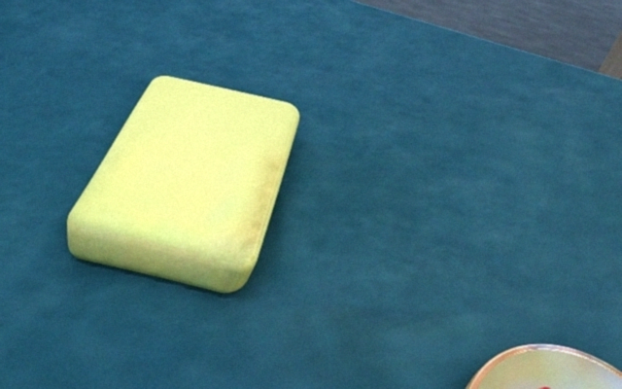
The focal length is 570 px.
Where along the depth axis is the yellow sponge, counting from the camera in cm? A rough figure will do. Leave out the unit.
=> 25
Would you say the yellow sponge is wider than 10 cm?
=> No.
